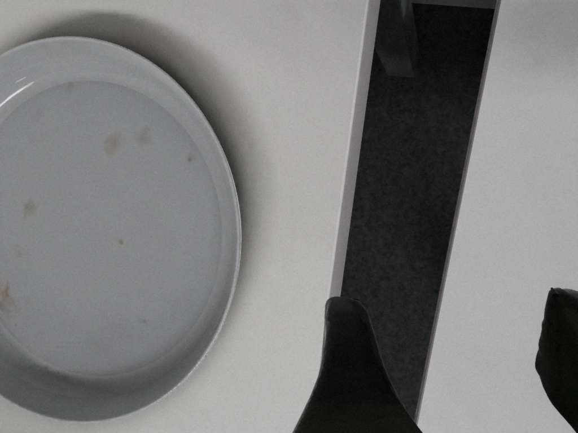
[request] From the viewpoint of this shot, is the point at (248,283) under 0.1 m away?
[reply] Nope.
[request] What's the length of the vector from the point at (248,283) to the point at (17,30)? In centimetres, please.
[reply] The segment joining the point at (248,283) and the point at (17,30) has a length of 18.2 cm.
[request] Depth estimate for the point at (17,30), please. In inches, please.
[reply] From the viewpoint of this photo, the point at (17,30) is 10.9 in away.
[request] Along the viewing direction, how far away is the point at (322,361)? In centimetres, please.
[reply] Relative to the camera, the point at (322,361) sits at a depth of 8.7 cm.
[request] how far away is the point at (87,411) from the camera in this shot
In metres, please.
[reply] From the viewpoint of this photo, the point at (87,411) is 0.257 m away.
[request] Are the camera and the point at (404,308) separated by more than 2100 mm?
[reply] Nope.
